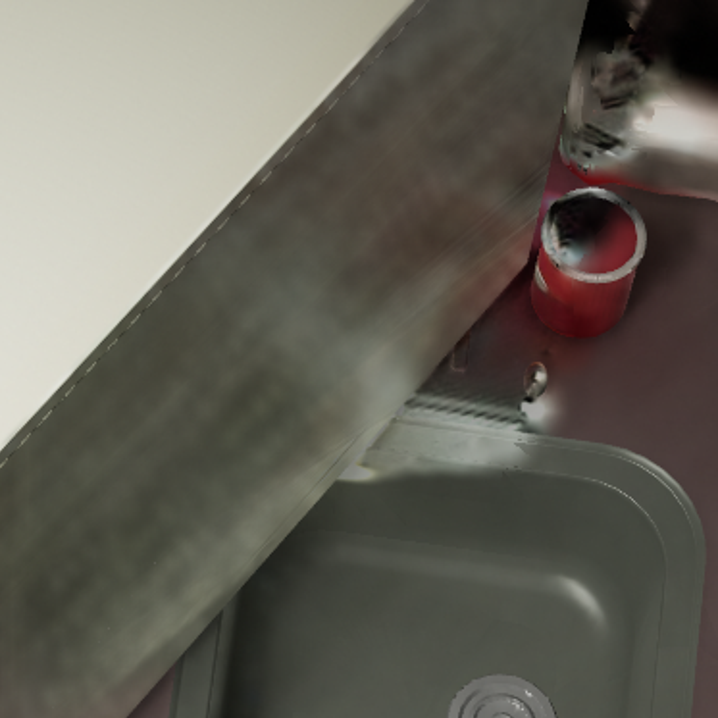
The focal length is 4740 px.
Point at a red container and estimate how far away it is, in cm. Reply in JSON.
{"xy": [603, 256], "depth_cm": 381.5}
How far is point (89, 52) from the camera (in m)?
3.12
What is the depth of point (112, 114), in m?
3.10
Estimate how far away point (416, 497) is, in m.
3.92
